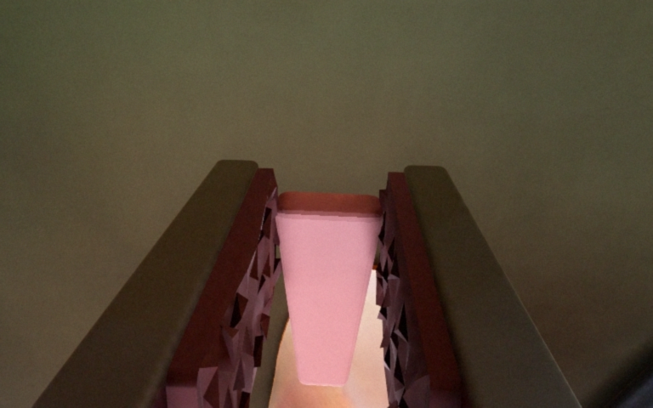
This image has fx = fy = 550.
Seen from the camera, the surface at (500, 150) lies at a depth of 0.128 m.
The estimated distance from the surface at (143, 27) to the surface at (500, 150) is 0.083 m.
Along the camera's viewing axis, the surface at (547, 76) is 0.117 m out.
